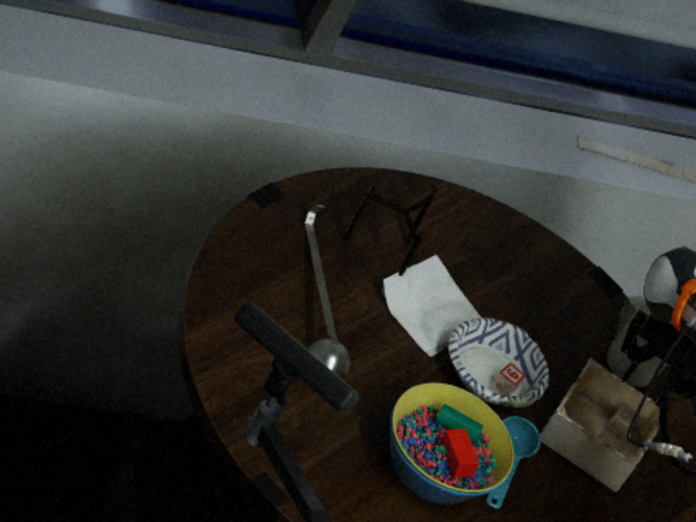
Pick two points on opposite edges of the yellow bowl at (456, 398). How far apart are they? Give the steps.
Physical size ≈ 17.5 cm
Opposite edges: (397, 401), (508, 475)
Size in the image = sqrt((508 - 397)^2 + (475 - 401)^2) = 133 px
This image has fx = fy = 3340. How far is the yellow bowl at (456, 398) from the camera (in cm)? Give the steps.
Distance from the camera = focal length * physical size / size in the image = 3340 * 17.5 / 133 = 439.5 cm
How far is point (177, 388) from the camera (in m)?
5.52
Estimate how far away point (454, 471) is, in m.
4.37
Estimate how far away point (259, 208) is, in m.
4.63
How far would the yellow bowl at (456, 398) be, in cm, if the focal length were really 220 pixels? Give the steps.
Distance from the camera = focal length * physical size / size in the image = 220 * 17.5 / 133 = 28.9 cm
